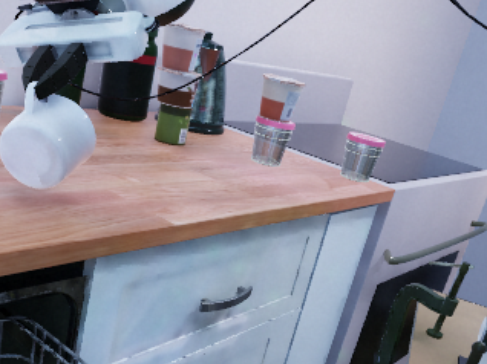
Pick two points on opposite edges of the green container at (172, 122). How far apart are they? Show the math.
Physical size ≈ 7.6 cm
Opposite edges: (169, 144), (176, 107)
Apparent size = sqrt((176 - 169)^2 + (144 - 107)^2) = 38 px
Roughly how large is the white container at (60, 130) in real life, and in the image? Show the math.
Physical size ≈ 11.6 cm
Opposite edges: (24, 183), (70, 101)
Apparent size = sqrt((70 - 24)^2 + (183 - 101)^2) = 94 px
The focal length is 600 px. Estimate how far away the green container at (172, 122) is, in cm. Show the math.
Depth = focal length * physical size / apparent size = 600 * 7.6 / 38 = 120.0 cm
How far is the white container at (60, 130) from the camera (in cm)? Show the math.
Depth = focal length * physical size / apparent size = 600 * 11.6 / 94 = 74.0 cm
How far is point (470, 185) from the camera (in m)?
1.72
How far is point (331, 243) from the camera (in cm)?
123.0
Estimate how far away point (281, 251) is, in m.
1.09
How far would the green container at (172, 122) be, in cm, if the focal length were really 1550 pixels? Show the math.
Depth = focal length * physical size / apparent size = 1550 * 7.6 / 38 = 310.0 cm
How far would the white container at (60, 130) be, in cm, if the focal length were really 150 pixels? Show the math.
Depth = focal length * physical size / apparent size = 150 * 11.6 / 94 = 18.5 cm
